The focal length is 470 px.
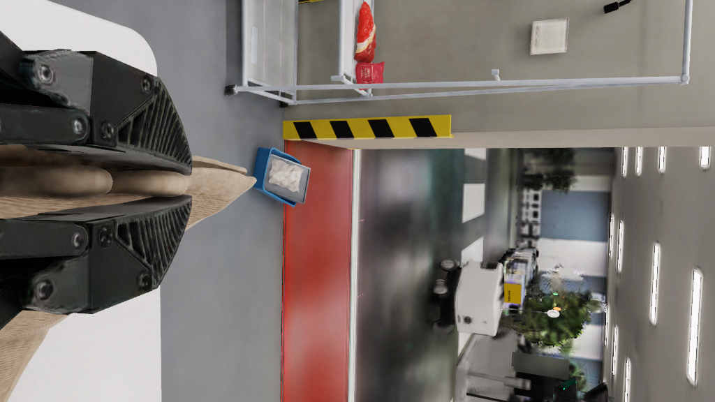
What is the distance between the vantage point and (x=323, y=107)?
2146mm

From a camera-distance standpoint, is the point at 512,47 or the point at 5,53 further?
the point at 512,47

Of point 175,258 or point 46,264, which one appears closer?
point 46,264

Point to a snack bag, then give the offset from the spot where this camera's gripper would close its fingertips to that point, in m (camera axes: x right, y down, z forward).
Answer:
[367,51], offset (0.116, -0.572, 1.631)

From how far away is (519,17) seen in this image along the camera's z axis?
180.6 centimetres

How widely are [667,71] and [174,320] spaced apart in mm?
1907

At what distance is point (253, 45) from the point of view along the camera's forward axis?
1858mm

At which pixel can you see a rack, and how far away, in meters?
(262, 46), 1.917 meters

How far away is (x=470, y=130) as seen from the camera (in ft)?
6.20

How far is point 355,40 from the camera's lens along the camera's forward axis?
1.83m

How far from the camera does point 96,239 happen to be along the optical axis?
0.12 meters

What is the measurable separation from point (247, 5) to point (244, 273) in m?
1.08

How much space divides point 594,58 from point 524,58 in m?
0.24

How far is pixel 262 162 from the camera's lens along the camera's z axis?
1.99m

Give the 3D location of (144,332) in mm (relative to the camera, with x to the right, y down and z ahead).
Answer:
(-241, 149, 533)

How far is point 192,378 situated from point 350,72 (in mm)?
1278

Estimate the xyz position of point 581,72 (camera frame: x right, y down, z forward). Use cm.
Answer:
(82.1, -47.0, 172.7)

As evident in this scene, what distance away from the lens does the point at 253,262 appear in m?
2.05

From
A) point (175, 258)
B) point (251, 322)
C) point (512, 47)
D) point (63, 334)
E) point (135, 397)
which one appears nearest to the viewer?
point (63, 334)
